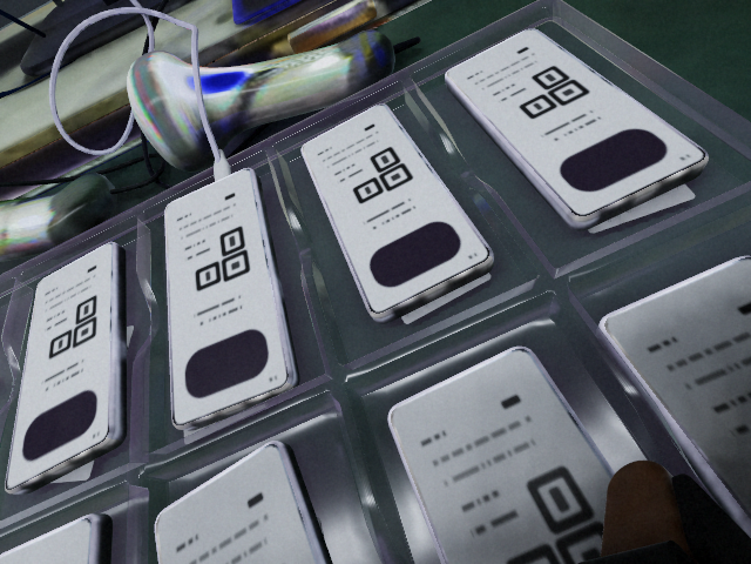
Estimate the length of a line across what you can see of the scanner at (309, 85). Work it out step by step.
Actual size ≈ 12.5 cm
Edge pixels: (205, 109), (394, 67)
Size in the image = √((394 − 205)² + (109 − 67)²) = 194 px
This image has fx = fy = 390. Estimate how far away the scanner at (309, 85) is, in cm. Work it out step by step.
Depth = focal length × actual size / size in the image = 390 × 12.5 / 194 = 25.1 cm
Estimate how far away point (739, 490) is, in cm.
11.2
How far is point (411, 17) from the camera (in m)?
0.31
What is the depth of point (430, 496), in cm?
13.5
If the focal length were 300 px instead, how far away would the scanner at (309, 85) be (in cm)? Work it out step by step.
Depth = focal length × actual size / size in the image = 300 × 12.5 / 194 = 19.3 cm
